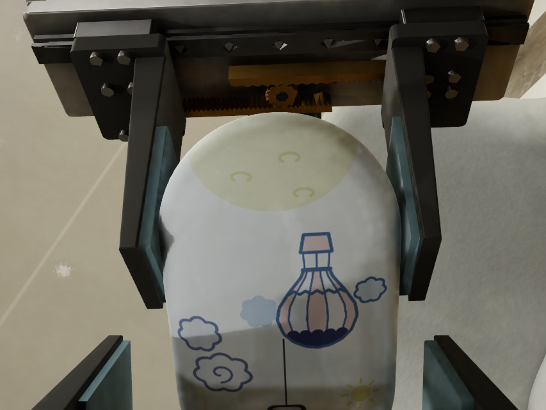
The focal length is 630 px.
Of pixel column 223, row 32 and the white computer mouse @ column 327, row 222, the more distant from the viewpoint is pixel column 223, row 32.
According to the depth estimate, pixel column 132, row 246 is 0.15 meters from the camera.
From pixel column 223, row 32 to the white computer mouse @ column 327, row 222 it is 0.08 meters.
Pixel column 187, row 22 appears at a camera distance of 0.19 meters.
